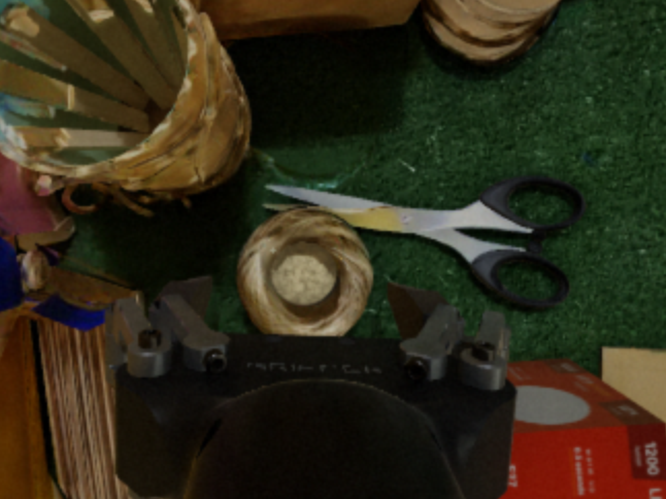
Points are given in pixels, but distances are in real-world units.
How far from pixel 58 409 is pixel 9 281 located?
12.7cm

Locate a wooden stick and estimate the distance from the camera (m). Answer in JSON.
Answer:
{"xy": [9, 83], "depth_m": 0.140}

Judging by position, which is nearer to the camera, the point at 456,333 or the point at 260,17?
the point at 456,333

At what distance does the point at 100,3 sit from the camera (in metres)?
0.151

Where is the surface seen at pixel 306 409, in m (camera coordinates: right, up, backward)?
(-0.005, -0.025, -0.084)

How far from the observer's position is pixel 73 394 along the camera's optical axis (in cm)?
25.1

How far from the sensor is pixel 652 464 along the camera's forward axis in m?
0.207

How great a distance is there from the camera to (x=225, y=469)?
7.6cm

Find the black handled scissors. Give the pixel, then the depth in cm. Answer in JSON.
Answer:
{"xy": [479, 211], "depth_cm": 26.3}

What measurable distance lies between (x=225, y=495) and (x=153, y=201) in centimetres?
17.7

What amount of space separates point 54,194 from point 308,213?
12.8cm

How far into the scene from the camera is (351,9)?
0.226m

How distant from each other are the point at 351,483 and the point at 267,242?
173mm

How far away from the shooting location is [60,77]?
0.179 metres

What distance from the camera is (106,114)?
0.200 meters

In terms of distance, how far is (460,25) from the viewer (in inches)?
9.33

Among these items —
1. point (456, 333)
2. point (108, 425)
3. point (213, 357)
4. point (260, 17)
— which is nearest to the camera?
point (213, 357)

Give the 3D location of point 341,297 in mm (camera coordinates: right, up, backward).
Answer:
(2, -21, -236)

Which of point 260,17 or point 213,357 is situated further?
point 260,17

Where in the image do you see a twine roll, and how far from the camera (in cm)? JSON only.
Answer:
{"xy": [291, 248], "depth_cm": 25.3}
